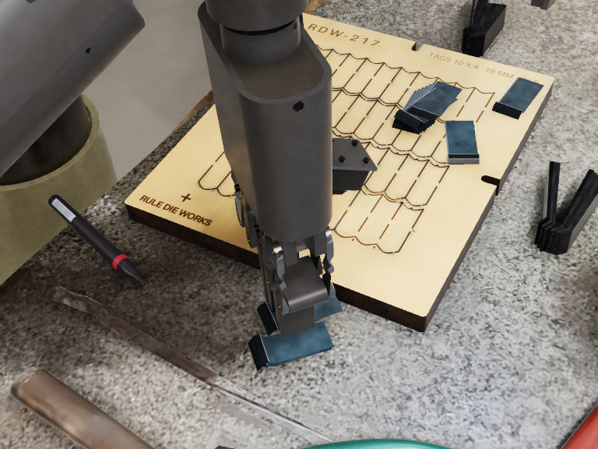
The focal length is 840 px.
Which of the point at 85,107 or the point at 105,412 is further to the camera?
the point at 85,107

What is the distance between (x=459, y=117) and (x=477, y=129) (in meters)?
0.021

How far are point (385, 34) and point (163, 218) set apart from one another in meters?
0.291

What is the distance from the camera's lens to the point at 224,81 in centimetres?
40.0

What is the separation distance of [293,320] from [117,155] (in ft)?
5.836

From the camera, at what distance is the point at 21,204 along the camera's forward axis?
30.22 inches

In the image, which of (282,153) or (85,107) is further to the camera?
(85,107)

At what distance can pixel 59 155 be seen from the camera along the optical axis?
767mm

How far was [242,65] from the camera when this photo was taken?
1.268 feet

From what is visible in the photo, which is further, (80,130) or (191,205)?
(80,130)

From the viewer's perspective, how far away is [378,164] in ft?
2.175

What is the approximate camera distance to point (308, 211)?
0.421 metres

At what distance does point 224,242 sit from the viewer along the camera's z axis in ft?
2.023

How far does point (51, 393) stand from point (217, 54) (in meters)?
0.253

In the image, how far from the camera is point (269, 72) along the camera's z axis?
381 millimetres

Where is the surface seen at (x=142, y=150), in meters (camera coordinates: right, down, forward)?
(-0.416, -0.198, 2.237)

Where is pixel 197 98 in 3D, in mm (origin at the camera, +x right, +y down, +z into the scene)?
(-287, -356, 2375)
